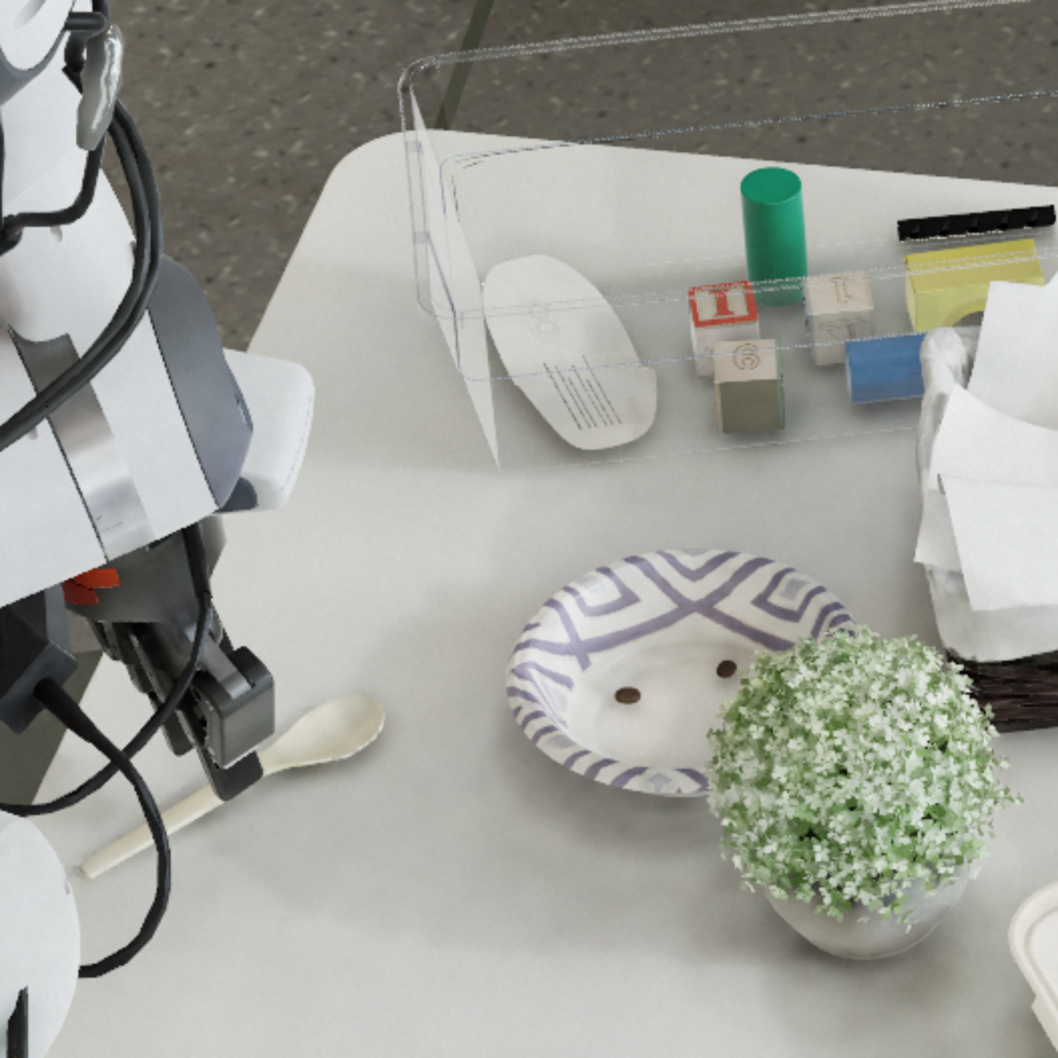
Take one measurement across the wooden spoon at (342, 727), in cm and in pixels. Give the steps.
Real size ≈ 4.9 cm
Edge pixels: (271, 745), (383, 717)
Size in pixels = √((383 - 271)² + (745 - 717)²) = 115 px
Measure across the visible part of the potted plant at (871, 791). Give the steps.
Real size ≈ 11.9 cm
Edge pixels: (741, 690), (971, 869)
Size in pixels = √((971 - 741)² + (869 - 690)²) = 291 px
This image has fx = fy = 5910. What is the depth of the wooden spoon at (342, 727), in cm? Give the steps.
Distance from the camera = focal length × real size / size in pixels = 5910 × 4.9 / 115 = 251.8 cm
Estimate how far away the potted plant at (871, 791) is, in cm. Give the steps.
Distance from the camera = focal length × real size / size in pixels = 5910 × 11.9 / 291 = 241.7 cm
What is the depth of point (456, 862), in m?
2.45
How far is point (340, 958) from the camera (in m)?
2.41
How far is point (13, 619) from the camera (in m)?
2.28
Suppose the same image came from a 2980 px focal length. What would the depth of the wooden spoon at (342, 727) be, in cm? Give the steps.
Distance from the camera = focal length × real size / size in pixels = 2980 × 4.9 / 115 = 127.0 cm
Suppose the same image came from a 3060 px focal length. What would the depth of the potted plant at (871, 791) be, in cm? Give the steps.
Distance from the camera = focal length × real size / size in pixels = 3060 × 11.9 / 291 = 125.1 cm
